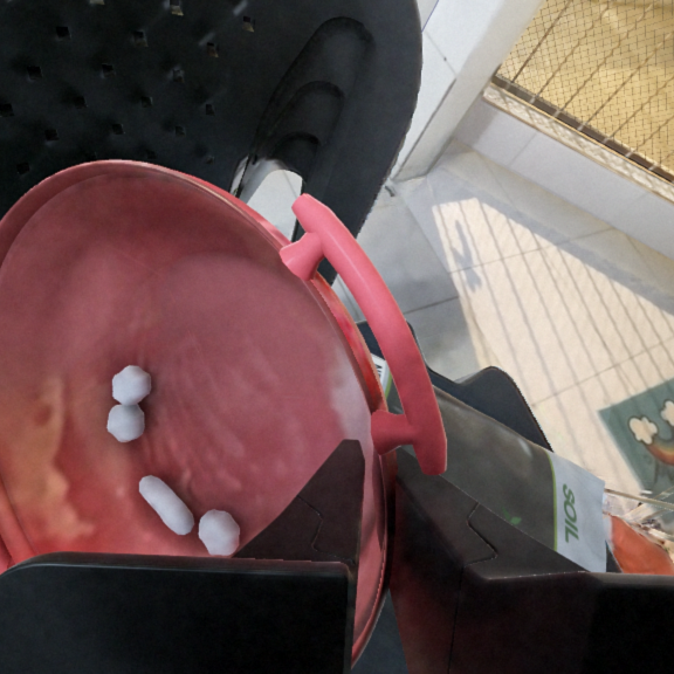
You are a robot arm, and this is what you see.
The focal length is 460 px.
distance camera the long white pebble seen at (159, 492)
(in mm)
160 millimeters
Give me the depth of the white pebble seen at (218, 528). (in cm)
14.7 centimeters
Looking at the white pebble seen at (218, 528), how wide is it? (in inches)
0.5 inches
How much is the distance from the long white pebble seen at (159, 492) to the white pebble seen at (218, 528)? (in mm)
27 millimeters
